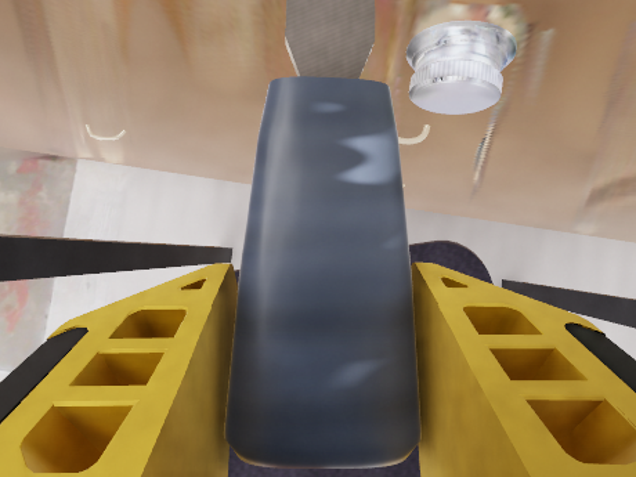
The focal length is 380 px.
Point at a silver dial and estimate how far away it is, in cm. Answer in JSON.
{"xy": [465, 55], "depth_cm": 24.7}
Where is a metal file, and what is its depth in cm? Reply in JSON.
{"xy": [314, 148], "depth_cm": 8.0}
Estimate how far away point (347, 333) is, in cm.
7.6
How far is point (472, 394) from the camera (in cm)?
5.5
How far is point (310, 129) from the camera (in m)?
0.081
